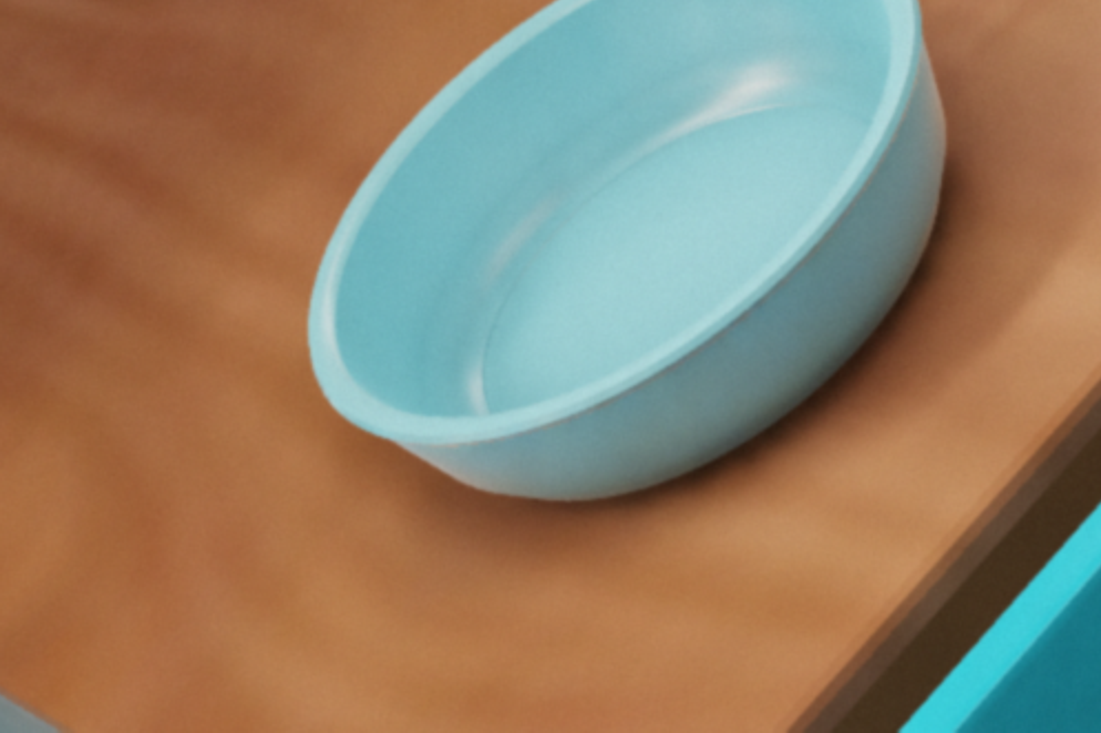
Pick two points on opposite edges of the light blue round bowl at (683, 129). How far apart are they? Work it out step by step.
Actual size ≈ 6.9 cm
Opposite edges: (369, 431), (921, 18)
Size in the image = √((921 − 369)² + (431 − 18)²) = 689 px
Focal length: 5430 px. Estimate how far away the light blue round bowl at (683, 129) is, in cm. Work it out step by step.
Depth = focal length × actual size ÷ size in the image = 5430 × 6.9 ÷ 689 = 54.4 cm
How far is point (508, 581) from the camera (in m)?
0.543
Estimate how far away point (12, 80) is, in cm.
68.1
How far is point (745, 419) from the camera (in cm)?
53.1
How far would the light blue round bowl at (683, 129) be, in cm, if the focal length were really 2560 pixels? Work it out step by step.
Depth = focal length × actual size ÷ size in the image = 2560 × 6.9 ÷ 689 = 25.6 cm
